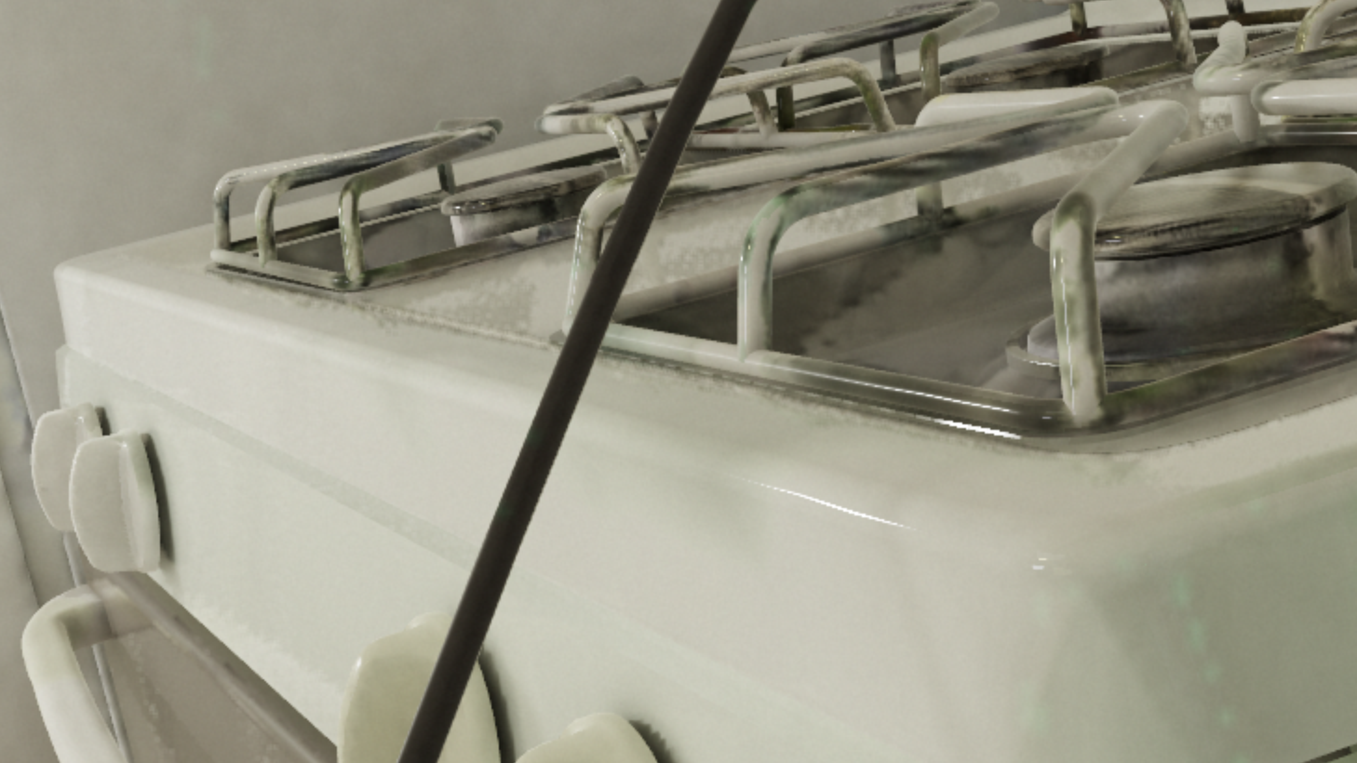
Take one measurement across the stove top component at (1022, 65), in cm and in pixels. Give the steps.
Physical size ≈ 6.4 cm
Edge pixels: (945, 81), (1109, 48)
Size in the image = √((1109 − 945)² + (81 − 48)²) = 167 px
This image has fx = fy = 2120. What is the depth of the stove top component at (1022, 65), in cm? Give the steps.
Depth = focal length × physical size / size in the image = 2120 × 6.4 / 167 = 81.2 cm
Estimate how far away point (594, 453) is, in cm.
37.2
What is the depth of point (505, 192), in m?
0.79
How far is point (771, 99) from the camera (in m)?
1.01
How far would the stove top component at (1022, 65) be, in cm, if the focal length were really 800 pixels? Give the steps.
Depth = focal length × physical size / size in the image = 800 × 6.4 / 167 = 30.7 cm
